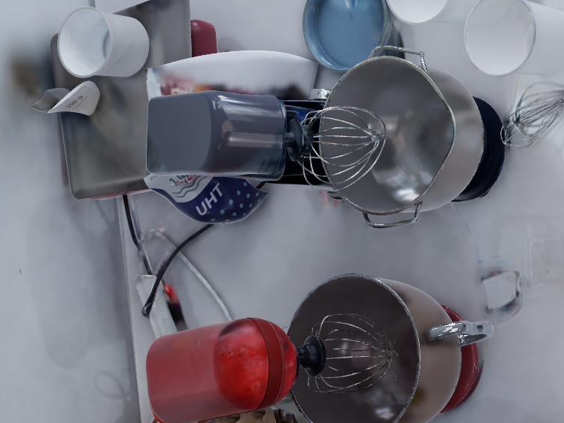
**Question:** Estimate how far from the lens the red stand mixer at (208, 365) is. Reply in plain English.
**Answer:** It's roughly 4.37 m from the lens.

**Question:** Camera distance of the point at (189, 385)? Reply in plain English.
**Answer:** It's about 4.43 m away.

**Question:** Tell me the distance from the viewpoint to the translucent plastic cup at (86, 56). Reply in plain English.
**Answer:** Roughly 4.83 m.

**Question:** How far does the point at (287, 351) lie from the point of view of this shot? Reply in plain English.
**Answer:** Roughly 4.36 m.

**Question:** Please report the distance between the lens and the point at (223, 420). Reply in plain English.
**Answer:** 4.78 m.

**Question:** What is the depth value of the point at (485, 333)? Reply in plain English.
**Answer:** It's roughly 4.47 m from the lens.

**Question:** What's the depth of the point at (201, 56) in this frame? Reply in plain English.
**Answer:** 4.74 m or so.

